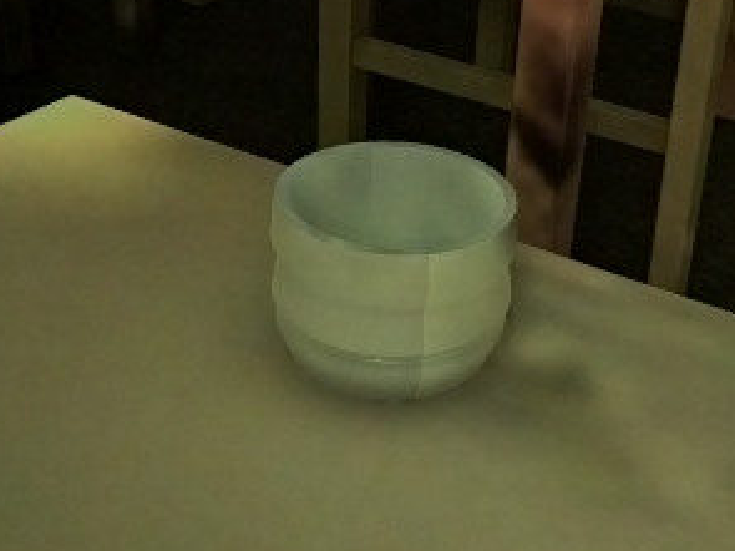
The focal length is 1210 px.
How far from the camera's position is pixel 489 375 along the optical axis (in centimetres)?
32.4

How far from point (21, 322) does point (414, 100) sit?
50.60 inches

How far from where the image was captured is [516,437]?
0.30 meters

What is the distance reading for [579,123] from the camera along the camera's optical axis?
3.302ft

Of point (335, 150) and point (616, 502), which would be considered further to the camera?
point (335, 150)

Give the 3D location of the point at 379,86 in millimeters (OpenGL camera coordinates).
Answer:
(16, 235, -1505)

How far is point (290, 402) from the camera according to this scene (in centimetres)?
31.3

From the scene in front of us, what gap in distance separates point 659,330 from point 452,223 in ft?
0.22

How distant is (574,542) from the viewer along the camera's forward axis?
27.1cm

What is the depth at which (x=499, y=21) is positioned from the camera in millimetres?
1514

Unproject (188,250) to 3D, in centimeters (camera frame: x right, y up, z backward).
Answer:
(-5.4, 0.8, -37.5)

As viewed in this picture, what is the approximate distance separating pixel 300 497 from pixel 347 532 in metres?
0.02

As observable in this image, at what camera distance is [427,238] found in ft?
1.14

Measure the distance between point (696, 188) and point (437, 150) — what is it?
0.80 m

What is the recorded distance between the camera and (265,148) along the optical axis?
1457mm

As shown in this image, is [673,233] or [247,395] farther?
[673,233]

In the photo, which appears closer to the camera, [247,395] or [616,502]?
[616,502]
